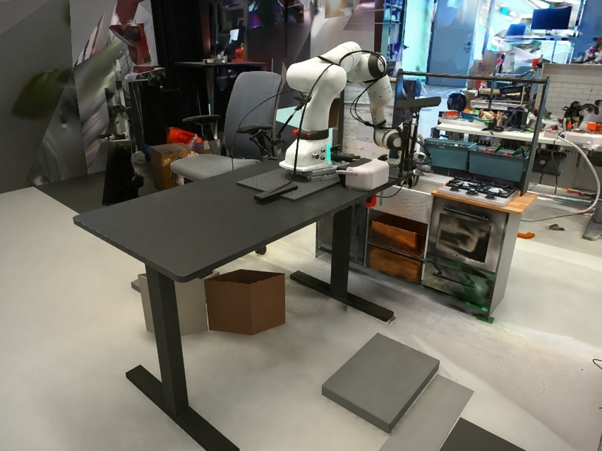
(1) how far is the oven drawer near (x=450, y=277) from the oven door near (x=477, y=224) in real life
[m]
Solution: 0.3 m
(2) Distance of the oven door near (x=477, y=224) from the lens in m?
Solution: 2.1 m
(3) From the camera, how far is pixel (x=459, y=214) in m?
Solution: 2.1 m
(4) Pixel (x=125, y=266) and the oven drawer near (x=450, y=277): which one is nearer to the camera?
Solution: The oven drawer near (x=450, y=277)
(5) From where this photo was taken, how far away is pixel (x=586, y=153) in m?
Solution: 2.9 m
